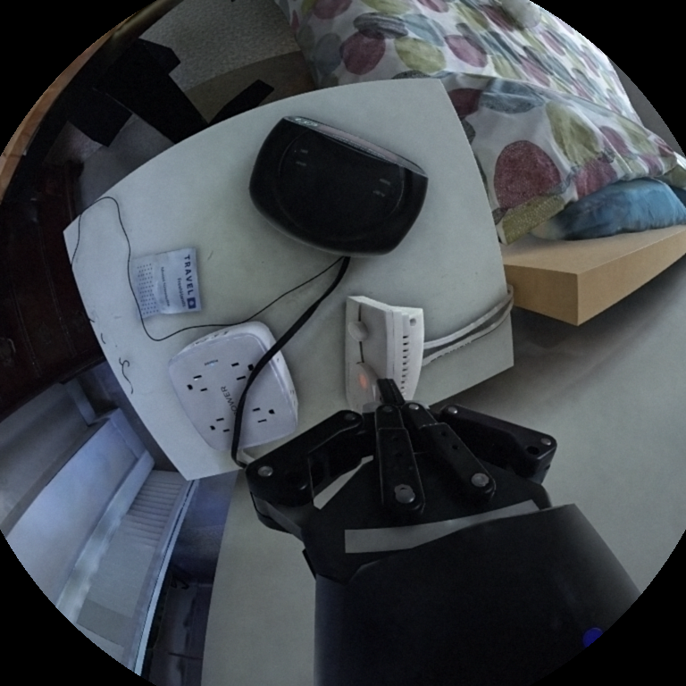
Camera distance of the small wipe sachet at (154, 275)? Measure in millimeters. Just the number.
206

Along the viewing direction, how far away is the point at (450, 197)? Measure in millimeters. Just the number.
224

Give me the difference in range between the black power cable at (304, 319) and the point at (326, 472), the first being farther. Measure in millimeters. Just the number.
107

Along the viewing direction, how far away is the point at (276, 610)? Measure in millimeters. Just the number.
143

